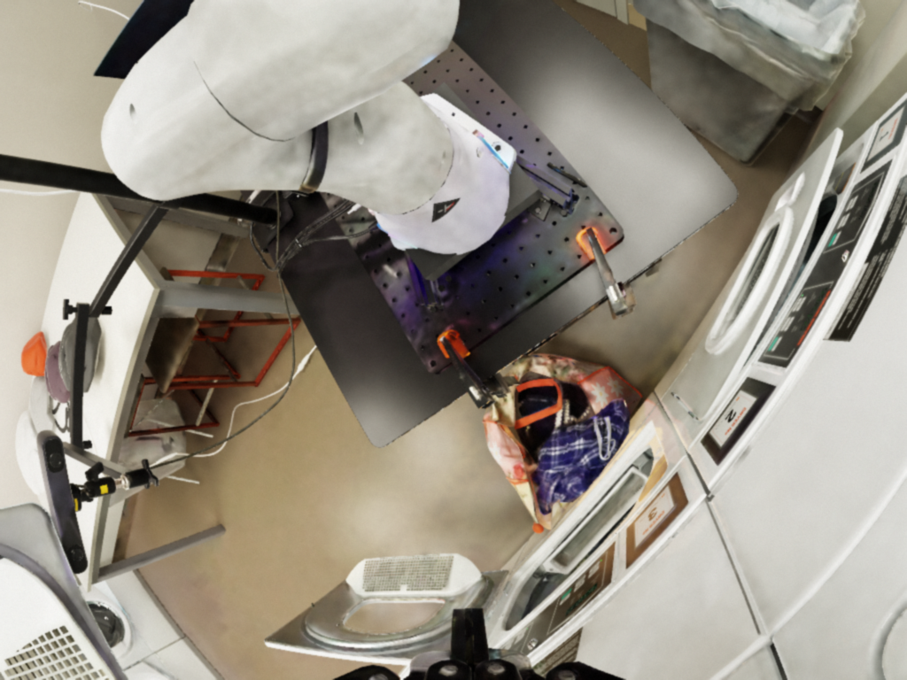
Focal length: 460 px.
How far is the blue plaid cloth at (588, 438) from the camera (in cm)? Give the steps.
Actual span ≈ 39.7 cm
Opposite edges: (536, 500), (623, 398)
Span in the image = sqrt((623 - 536)^2 + (500 - 398)^2) = 134 px
Distance from the camera = focal length * actual span / span in the image = 460 * 39.7 / 134 = 136.3 cm
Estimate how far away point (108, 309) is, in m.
0.615
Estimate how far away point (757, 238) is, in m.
0.880
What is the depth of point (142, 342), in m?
1.142
